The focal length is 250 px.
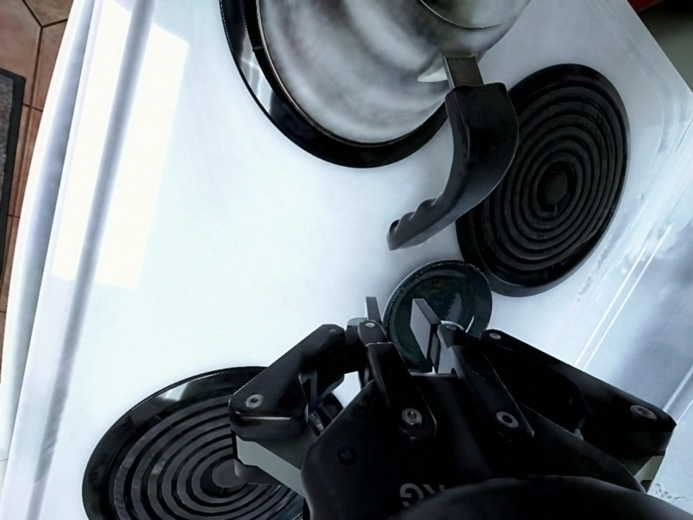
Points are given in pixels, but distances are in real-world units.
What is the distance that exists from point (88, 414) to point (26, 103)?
1125 mm

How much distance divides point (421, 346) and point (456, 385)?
0.058 metres

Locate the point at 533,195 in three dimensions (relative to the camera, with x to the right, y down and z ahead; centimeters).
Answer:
(19.6, -6.8, 25.8)

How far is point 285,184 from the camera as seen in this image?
19.7 centimetres

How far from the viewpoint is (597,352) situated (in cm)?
34.3

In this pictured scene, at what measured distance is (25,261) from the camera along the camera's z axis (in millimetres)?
211

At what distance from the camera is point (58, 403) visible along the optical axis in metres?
0.190

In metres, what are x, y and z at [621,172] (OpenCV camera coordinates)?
(0.329, -0.105, 0.295)

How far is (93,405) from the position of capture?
0.655ft

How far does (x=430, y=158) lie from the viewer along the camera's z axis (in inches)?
8.88

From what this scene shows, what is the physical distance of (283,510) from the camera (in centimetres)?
27.6

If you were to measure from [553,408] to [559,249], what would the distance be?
0.265 meters

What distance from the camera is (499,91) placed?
0.333ft

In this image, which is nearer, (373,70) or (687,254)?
(373,70)

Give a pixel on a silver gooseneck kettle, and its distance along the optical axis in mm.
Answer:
(413, 67), 114 mm

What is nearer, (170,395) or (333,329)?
(333,329)

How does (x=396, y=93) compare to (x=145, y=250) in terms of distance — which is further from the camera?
(x=145, y=250)

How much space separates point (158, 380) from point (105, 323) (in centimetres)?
6.3
